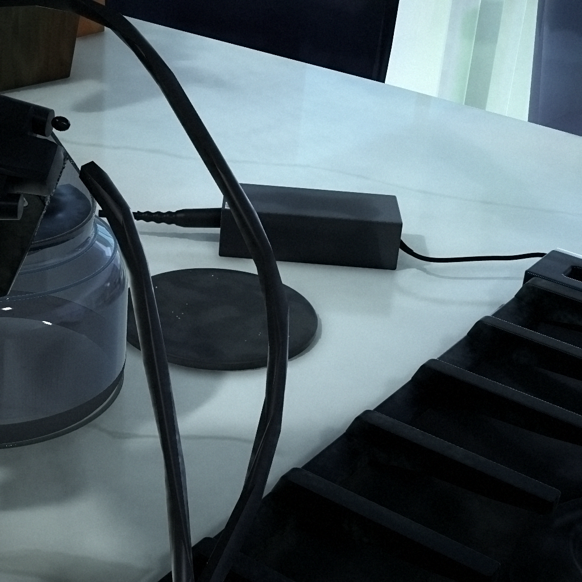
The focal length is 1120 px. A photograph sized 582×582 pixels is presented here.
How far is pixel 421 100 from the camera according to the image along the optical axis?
1.047 metres

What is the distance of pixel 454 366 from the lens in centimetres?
53.6

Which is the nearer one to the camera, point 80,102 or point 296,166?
point 296,166

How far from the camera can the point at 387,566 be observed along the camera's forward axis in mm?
473

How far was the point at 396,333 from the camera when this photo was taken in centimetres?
62.8

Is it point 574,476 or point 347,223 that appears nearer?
point 574,476

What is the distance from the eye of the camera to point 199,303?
0.624 metres

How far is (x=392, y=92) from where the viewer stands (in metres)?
1.063

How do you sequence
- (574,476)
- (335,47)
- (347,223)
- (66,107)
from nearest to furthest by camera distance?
(574,476) → (347,223) → (66,107) → (335,47)

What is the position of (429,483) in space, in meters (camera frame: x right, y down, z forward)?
(0.064, 0.089, 0.517)

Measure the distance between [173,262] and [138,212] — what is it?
4.6 centimetres

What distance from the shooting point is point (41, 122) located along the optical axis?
0.866 feet

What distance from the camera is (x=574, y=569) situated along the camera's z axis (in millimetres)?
492

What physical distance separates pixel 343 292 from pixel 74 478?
23.7 cm

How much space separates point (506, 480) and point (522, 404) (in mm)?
62

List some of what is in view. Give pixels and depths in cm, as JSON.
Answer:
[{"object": "thin black cable", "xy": [469, 258], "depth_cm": 69.0}, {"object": "black power adapter", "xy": [361, 220], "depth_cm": 68.7}, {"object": "gas stovetop", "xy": [337, 513], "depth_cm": 43.6}]

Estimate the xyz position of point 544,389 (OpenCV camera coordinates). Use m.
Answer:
(0.136, 0.053, 0.603)

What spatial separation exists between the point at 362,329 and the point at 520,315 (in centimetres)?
8.8
